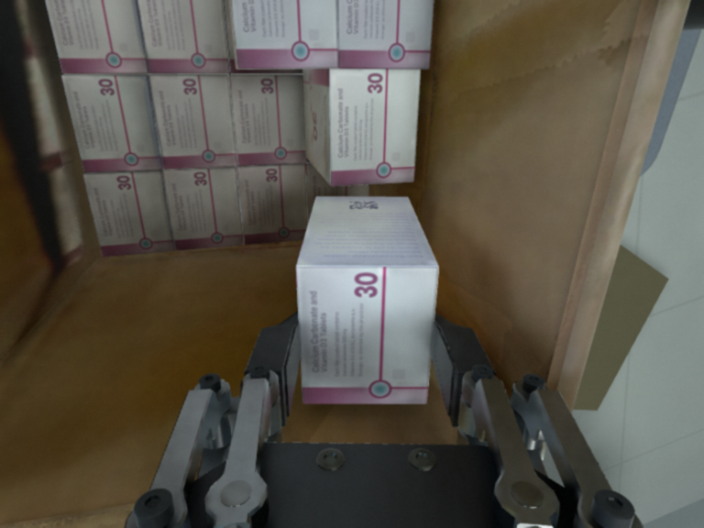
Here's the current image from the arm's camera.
How much more must the gripper move forward for its fingers to be level with the medicine box at <375, 142>? I need it in inches.
Answer: roughly 3.4 inches
Which way is the medicine box at <375, 142> from the fingertips, left or right, and how far? I need it in inches.
Answer: 0.3 inches to the right
